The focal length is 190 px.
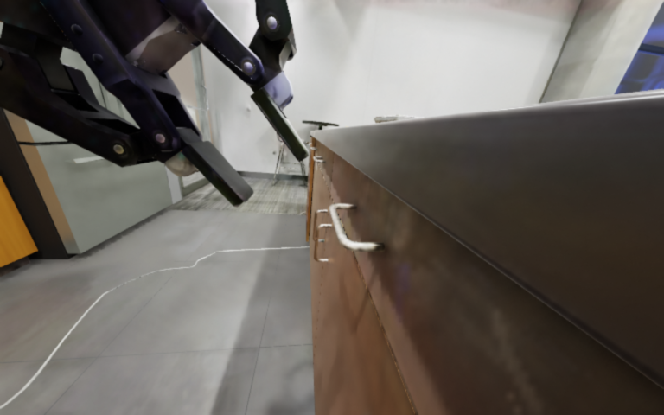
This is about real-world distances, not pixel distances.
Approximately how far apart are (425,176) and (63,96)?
0.537ft

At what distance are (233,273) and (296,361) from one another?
0.694 metres

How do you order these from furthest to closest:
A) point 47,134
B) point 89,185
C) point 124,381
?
point 89,185
point 47,134
point 124,381

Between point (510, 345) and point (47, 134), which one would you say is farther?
point (47, 134)

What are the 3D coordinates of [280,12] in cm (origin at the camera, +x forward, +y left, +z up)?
(7.8, 2.1, 7.8)

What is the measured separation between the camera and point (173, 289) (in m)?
1.100

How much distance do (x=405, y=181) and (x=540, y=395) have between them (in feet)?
0.261

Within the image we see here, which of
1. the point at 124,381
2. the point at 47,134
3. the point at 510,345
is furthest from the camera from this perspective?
the point at 47,134

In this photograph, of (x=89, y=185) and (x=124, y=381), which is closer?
(x=124, y=381)

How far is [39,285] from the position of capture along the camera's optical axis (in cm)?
103.6

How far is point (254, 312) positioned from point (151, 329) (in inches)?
17.06

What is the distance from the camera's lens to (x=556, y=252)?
37 millimetres

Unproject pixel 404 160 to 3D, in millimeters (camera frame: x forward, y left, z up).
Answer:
(95, -35, 23)

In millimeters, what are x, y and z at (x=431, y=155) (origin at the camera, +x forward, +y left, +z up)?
(75, -38, 20)

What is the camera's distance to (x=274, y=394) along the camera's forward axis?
0.708 metres

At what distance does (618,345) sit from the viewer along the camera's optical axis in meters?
0.029

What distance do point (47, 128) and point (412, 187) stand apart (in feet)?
0.516

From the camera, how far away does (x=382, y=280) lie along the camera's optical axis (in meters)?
0.163

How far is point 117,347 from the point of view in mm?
802

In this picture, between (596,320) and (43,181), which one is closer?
(596,320)

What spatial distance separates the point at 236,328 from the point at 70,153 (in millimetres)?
1413

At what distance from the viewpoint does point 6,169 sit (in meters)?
1.008

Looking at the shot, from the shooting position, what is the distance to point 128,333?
85.6 cm
